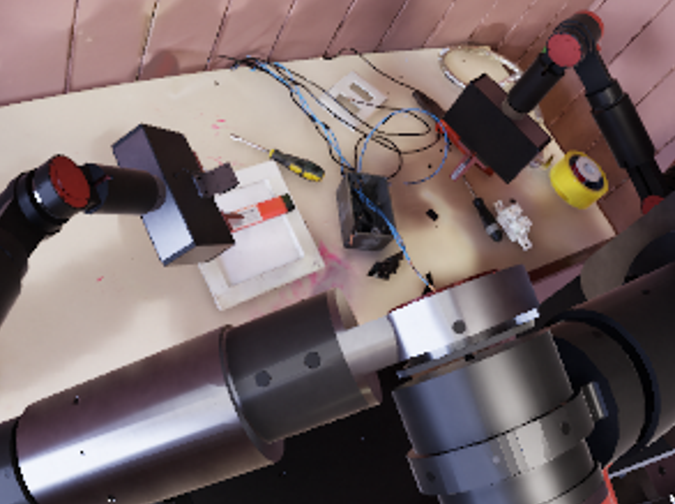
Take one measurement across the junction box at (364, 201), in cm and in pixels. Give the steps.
Physical span ≈ 11.9 cm
Opposite edges: (360, 172), (371, 250)
Span in pixels = √((371 − 360)² + (250 − 172)²) = 79 px
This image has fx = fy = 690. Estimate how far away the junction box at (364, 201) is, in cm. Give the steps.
Depth = focal length × physical span ÷ span in pixels = 690 × 11.9 ÷ 79 = 103.9 cm
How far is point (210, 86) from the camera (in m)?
1.00
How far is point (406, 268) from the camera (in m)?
1.00
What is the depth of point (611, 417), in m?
0.29
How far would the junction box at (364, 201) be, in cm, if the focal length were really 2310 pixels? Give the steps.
Depth = focal length × physical span ÷ span in pixels = 2310 × 11.9 ÷ 79 = 348.0 cm
